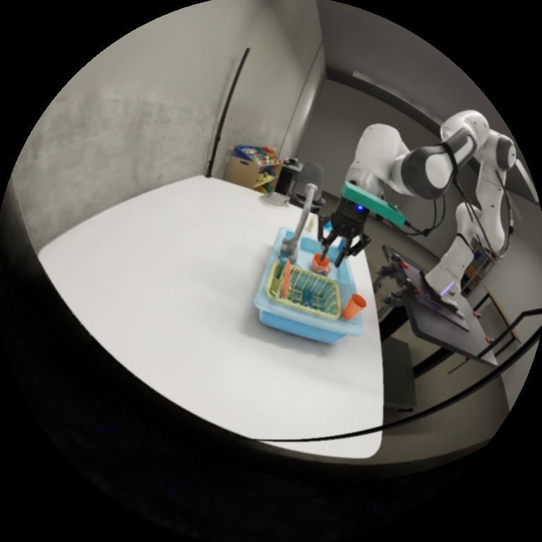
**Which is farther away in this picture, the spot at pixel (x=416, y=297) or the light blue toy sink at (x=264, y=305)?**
The spot at pixel (x=416, y=297)

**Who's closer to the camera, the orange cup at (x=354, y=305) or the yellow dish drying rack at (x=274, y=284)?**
The orange cup

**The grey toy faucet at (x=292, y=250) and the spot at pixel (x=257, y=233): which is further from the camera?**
The spot at pixel (x=257, y=233)

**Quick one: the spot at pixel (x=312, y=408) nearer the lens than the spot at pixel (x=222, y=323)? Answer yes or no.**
Yes

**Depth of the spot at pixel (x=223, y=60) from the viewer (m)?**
0.632m

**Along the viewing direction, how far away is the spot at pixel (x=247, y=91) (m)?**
1.094m

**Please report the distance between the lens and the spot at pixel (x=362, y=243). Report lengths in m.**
0.405m

